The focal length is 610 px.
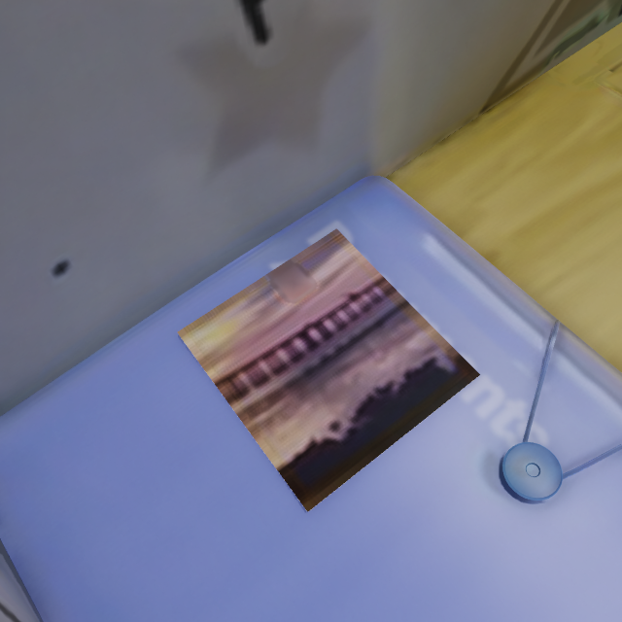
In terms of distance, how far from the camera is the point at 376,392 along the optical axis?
27.2cm

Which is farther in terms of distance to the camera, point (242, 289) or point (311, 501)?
point (242, 289)

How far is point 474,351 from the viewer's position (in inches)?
11.05

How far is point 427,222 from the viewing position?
0.318 m

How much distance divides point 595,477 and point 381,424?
0.089m

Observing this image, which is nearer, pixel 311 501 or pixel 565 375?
pixel 311 501

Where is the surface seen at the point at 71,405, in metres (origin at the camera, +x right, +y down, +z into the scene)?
(-0.108, 0.043, 0.276)

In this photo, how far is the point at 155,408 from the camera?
27.4 cm

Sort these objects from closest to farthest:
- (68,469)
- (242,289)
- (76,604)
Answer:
(76,604), (68,469), (242,289)

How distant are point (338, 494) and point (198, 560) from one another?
0.200 feet

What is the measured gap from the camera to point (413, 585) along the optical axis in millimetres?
233

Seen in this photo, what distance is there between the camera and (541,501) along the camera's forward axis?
0.809 feet

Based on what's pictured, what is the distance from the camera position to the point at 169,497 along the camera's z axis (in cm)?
25.4

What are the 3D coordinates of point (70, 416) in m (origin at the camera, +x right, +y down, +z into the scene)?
(-0.108, 0.047, 0.273)

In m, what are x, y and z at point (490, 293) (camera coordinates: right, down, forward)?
(0.087, -0.008, 0.295)

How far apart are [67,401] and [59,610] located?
8.6 cm

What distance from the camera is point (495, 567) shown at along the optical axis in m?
0.235

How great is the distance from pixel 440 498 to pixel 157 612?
0.119 m

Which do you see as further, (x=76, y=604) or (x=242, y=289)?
(x=242, y=289)

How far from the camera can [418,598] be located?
0.758ft

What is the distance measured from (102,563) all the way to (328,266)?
0.165 meters

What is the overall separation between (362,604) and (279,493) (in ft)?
0.173

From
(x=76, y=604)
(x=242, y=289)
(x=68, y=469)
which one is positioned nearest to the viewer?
(x=76, y=604)
